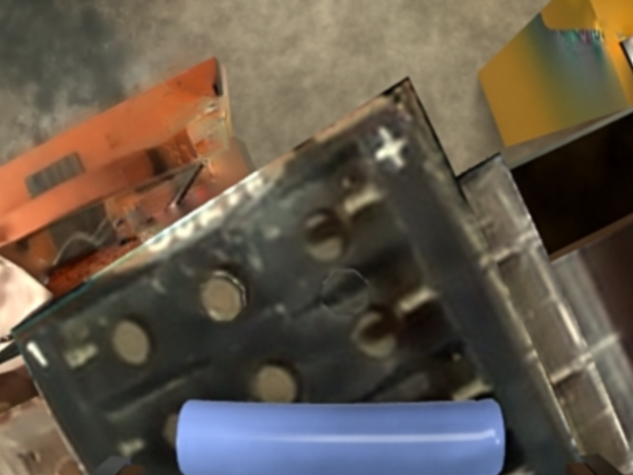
I'd like to know the distance between the spot at 512,441 and the orange box @ 3,202. In centimeters, please. Digits only.

59.9

Which would the camera see as farther away: the spot at 512,441 or the spot at 536,70?

spot at 536,70

Need depth of the spot at 168,329 from the camera. In centimeters, please. Digits only.

15.1

Find the distance between the orange box @ 3,202 and the camera. In centimeters, please. Digits only.

62.4

So how far away from us is the spot at 178,94 in this picture? In centimeters, please. Digits only.

60.7

Please compare the spot at 576,101 and the spot at 201,415 and say which is nearer to the camera.

spot at 201,415

Tell me how far into the scene the spot at 59,448 sits, measured from the camera. In centimeters, please. Digits only.

17.5

